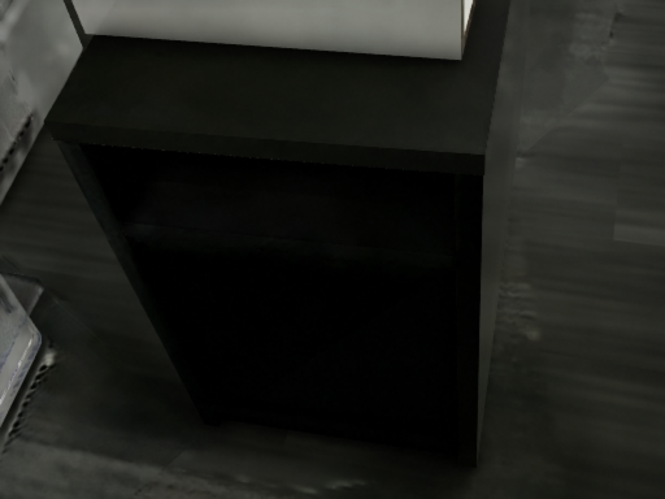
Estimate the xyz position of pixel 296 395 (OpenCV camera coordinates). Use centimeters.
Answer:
(-3.8, 15.3, 93.4)

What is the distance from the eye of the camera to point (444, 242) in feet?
2.20

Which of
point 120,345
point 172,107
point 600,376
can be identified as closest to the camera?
point 172,107

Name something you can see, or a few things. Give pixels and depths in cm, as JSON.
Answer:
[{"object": "black night stand", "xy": [285, 195], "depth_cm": 71.9}]

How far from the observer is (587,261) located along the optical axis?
1104 mm

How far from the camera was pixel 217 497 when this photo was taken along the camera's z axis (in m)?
0.97

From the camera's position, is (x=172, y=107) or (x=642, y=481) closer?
(x=172, y=107)

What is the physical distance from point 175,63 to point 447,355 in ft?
1.15

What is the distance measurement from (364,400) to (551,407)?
0.742 feet

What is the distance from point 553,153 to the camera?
1220 mm

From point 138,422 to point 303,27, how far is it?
57.4 cm

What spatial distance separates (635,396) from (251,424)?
1.415ft

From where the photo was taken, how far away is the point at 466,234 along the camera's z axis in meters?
0.64

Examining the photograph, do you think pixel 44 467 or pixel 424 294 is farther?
pixel 44 467

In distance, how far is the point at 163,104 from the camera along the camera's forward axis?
2.078 feet

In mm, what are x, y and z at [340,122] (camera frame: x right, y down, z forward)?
(6, -85, 601)

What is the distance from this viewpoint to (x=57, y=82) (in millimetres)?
1391

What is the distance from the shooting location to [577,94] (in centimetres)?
128.6
